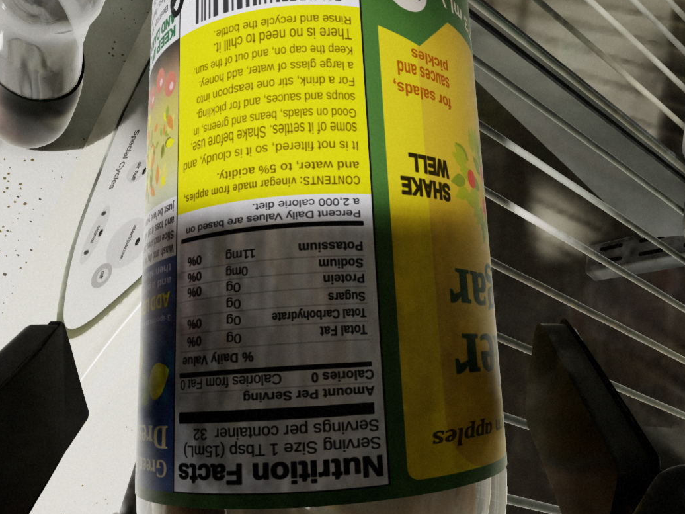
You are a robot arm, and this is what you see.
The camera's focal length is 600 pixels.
Q1. Of the two, pixel [405, 7] and pixel [584, 411], which one is farther back?
A1. Pixel [405, 7], by depth.

Q2. How far is it from pixel [57, 406] over to pixel [360, 22]? (Unit: centimetres)
A2. approx 8.4cm

Q3. Give me the range from the camera to pixel [57, 406]. (Unit: centimetres)
A3. Roughly 10.5cm from the viewpoint.

Q4. pixel [153, 244] further than 20cm from cam
(yes/no)
A4. No.

Q5. distance camera pixel [178, 208]
(Unit: centimetres)
A5. 10.1cm, roughly.

Q6. Is pixel [360, 22] less than 5.5cm away from where the picture was taken? (yes/no)
A6. No.

Q7. I need the actual distance from pixel [584, 411] to pixel [357, 14], not the on-screen one. (Unit: centimetres)
A7. I get 7.2cm.

Q8. Tell me how far into the scene pixel [357, 14] sits, measured from the camera. (Unit: centimetres)
A8. The depth is 10.0cm.

